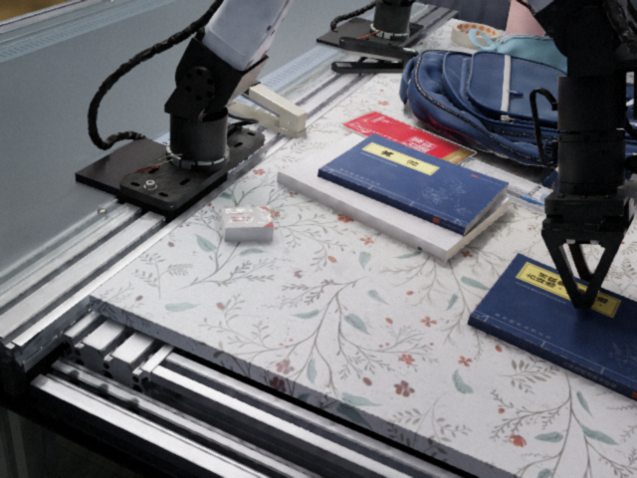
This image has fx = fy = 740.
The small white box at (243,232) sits 726 millimetres from the camera.
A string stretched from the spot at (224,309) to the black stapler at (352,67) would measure 639 millimetres.
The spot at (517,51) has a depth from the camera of 1234 millimetres.
